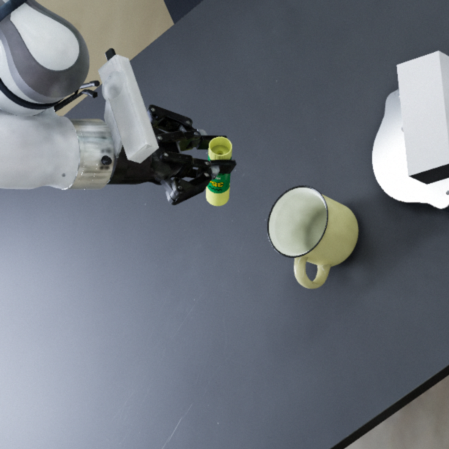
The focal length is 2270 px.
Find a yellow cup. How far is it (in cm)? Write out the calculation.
Pixel: (324, 223)
Opposite edges: (275, 201), (341, 262)
Apparent size = √((341 − 275)² + (262 − 201)²) = 90 px
Real size ≈ 11.8 cm
Distance from the camera = focal length × real size / apparent size = 2270 × 11.8 / 90 = 297.6 cm
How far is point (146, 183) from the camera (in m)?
3.203
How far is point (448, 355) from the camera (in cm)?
286.9
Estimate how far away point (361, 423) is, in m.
2.920
